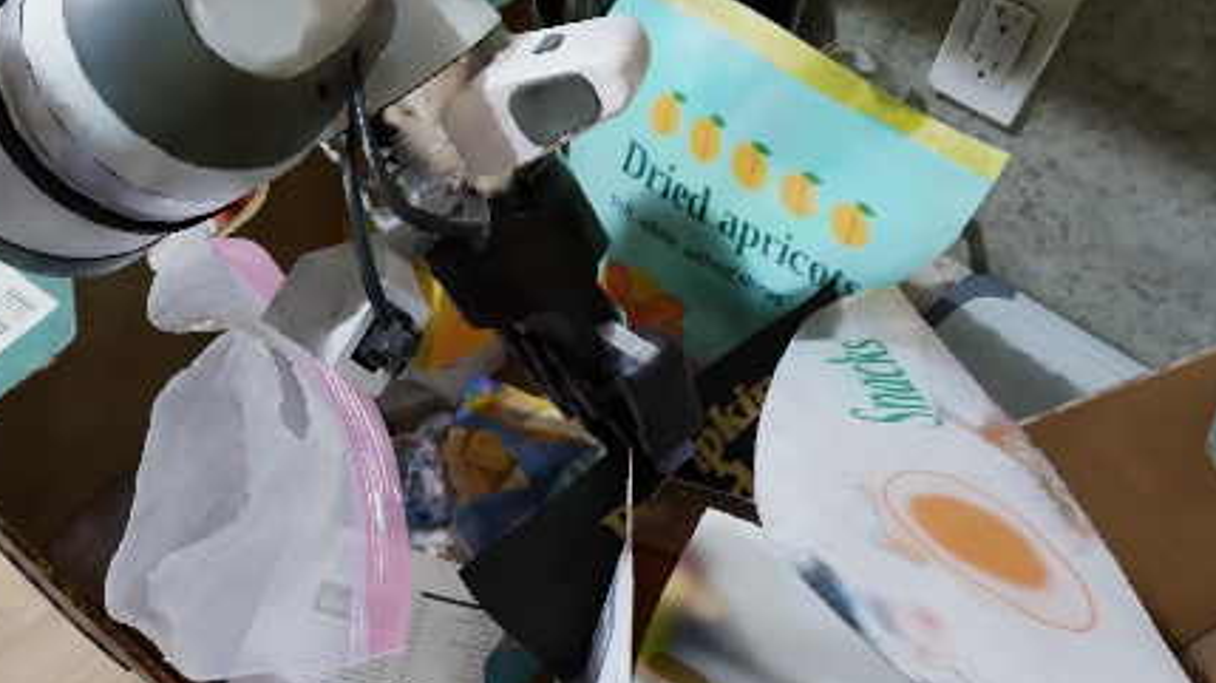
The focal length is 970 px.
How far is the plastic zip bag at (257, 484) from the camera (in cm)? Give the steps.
Real size ≈ 19.7 cm
Edges: (257, 247), (257, 673)
Apparent size = 673 - 247 = 426 px
Distance from the camera = focal length * real size / apparent size = 970 * 19.7 / 426 = 44.9 cm
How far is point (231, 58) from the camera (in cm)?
27.2
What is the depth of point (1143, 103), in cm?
64.1
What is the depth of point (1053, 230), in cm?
74.4
